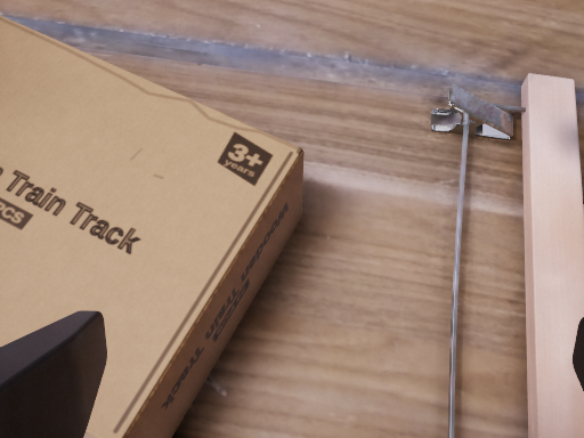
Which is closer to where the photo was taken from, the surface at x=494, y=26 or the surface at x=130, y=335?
the surface at x=130, y=335

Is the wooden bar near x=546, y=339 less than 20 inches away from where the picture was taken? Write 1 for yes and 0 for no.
1

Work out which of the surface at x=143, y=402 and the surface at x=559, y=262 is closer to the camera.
the surface at x=143, y=402

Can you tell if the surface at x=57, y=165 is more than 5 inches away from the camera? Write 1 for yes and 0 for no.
1

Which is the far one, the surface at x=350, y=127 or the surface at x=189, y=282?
the surface at x=350, y=127

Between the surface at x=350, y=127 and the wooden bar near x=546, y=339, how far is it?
6.3 inches

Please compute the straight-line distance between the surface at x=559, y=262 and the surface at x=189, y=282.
7.4 inches

